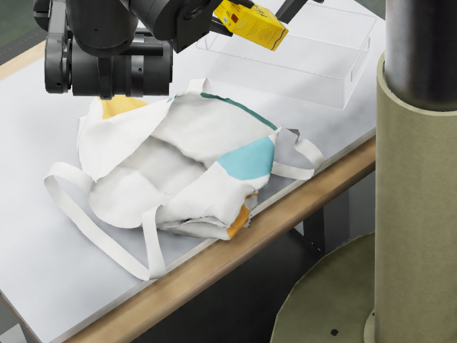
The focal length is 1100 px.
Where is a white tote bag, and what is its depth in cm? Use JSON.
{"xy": [177, 153], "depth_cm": 171.8}
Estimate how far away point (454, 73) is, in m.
1.26
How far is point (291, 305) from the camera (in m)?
1.87
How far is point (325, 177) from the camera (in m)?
1.69
